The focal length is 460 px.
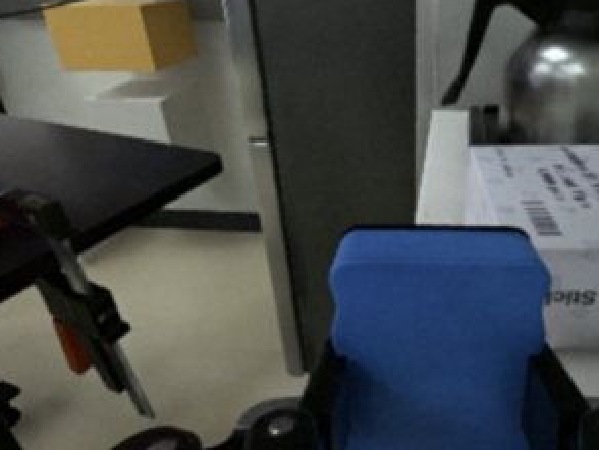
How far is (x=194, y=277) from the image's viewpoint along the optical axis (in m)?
1.883

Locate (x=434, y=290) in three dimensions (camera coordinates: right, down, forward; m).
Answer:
(0.032, 0.015, 0.103)

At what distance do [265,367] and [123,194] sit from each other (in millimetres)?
1046

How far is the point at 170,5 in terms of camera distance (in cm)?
155.6

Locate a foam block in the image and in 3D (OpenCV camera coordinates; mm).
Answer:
(455, 412), at (41, 48, 113)

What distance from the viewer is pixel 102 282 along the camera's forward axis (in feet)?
6.387

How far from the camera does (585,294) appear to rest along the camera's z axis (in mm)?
215

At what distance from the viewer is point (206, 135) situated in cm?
184.1

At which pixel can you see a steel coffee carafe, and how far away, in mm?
(587,78), 339 mm

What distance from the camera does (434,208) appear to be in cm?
38.8

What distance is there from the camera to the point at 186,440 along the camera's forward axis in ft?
0.279

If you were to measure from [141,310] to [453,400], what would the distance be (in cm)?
174.6

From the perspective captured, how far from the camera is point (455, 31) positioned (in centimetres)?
56.8

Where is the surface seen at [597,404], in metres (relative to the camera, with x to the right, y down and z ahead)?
(0.062, 0.037, 0.085)
